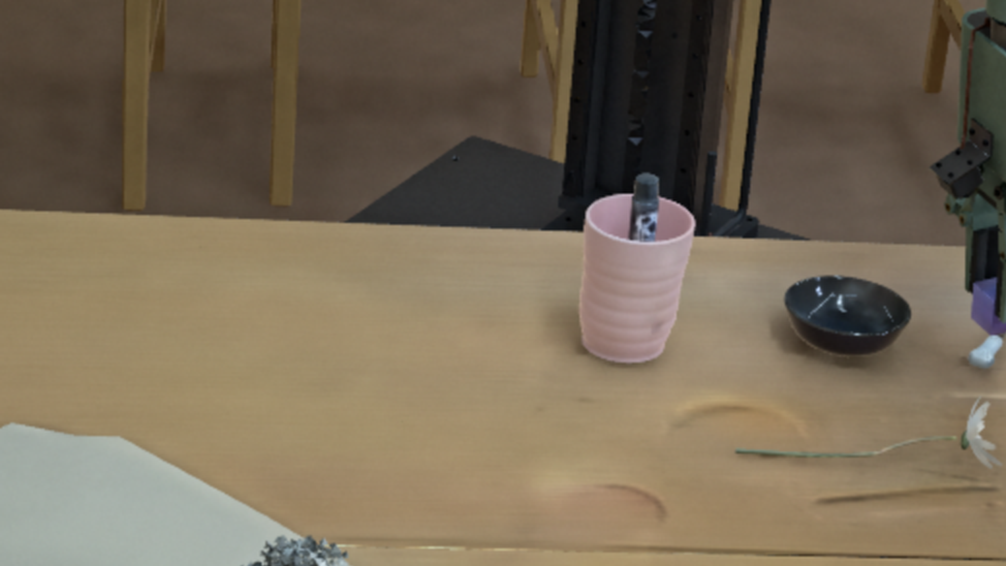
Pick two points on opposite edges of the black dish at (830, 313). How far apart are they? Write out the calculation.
Physical span ≈ 9.0 cm
Edge pixels: (789, 315), (910, 315)
Apparent span = 910 - 789 = 121 px
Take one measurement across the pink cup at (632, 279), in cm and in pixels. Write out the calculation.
Physical span ≈ 6.8 cm
Edge pixels: (583, 273), (680, 285)
Apparent span = sqrt((680 - 583)^2 + (285 - 273)^2) = 98 px
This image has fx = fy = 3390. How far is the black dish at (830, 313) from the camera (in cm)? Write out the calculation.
Depth = focal length * physical span / apparent span = 3390 * 9.0 / 121 = 252.1 cm
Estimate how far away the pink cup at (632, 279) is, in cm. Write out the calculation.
Depth = focal length * physical span / apparent span = 3390 * 6.8 / 98 = 235.2 cm
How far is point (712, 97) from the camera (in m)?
3.246
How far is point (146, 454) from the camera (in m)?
2.236
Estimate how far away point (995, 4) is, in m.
2.256
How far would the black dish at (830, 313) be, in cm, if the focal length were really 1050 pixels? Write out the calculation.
Depth = focal length * physical span / apparent span = 1050 * 9.0 / 121 = 78.1 cm
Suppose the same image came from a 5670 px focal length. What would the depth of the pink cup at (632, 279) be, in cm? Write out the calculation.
Depth = focal length * physical span / apparent span = 5670 * 6.8 / 98 = 393.4 cm
